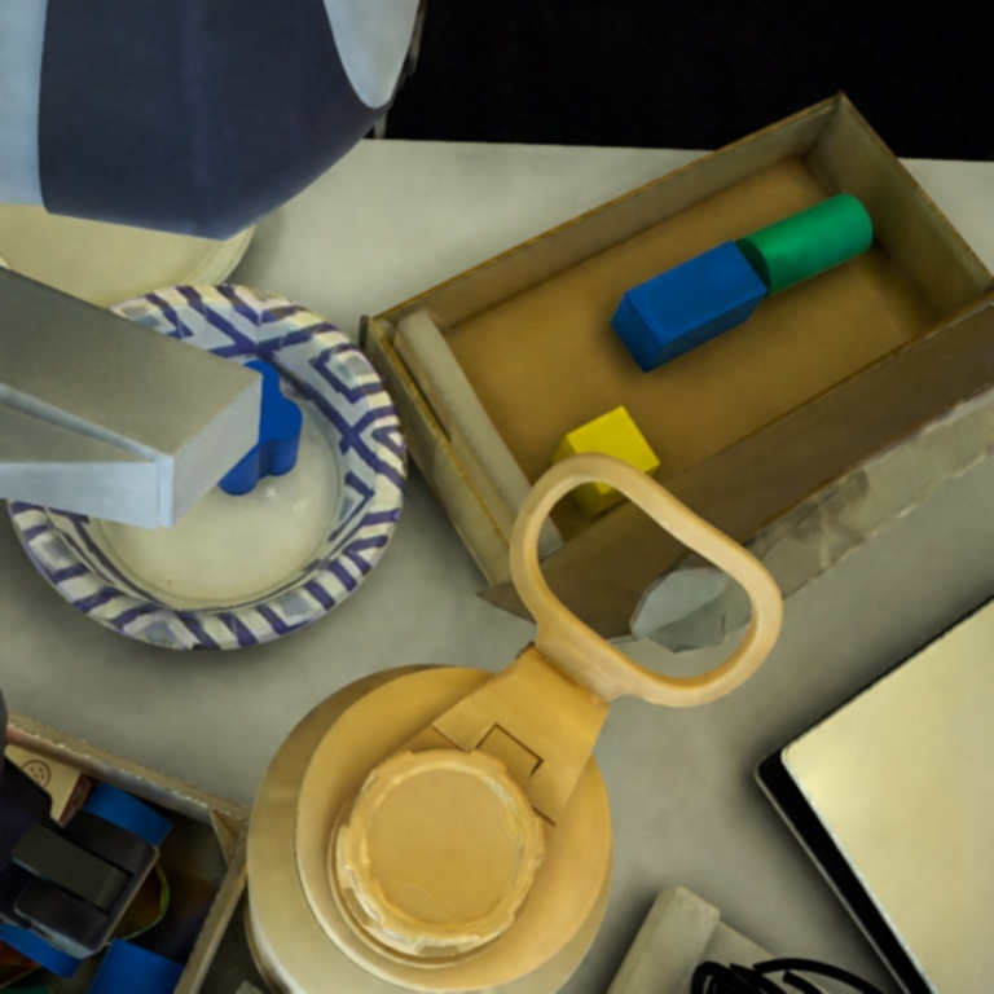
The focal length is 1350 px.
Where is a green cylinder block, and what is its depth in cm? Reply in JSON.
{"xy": [831, 228], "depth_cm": 60.9}
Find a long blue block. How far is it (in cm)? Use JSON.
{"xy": [690, 304], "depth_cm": 58.3}
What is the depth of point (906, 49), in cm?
169.6
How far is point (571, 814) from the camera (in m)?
0.293
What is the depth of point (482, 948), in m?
0.272
